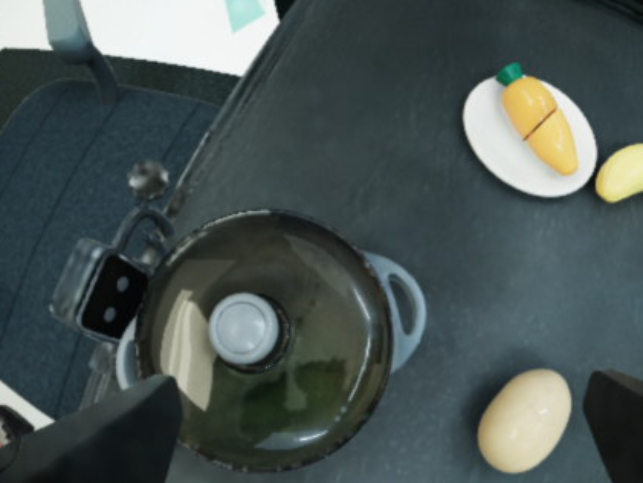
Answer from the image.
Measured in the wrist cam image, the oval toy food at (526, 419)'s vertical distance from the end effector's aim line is 0.070 m down.
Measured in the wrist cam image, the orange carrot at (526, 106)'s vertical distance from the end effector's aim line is 0.079 m up.
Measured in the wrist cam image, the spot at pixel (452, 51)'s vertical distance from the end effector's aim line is 0.127 m up.
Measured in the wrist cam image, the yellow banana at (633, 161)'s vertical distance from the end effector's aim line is 0.052 m up.
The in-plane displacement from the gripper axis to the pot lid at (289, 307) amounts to 0.032 m left and 0.014 m down.
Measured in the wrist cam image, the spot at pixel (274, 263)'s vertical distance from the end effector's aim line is 0.002 m up.
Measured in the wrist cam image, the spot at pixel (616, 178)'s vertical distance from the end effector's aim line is 0.040 m up.
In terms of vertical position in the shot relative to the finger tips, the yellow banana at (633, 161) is further up.
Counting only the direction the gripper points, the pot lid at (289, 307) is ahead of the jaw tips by 0.086 m.
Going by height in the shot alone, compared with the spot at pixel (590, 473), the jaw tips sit higher.
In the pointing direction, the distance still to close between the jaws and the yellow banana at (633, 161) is 0.173 m.
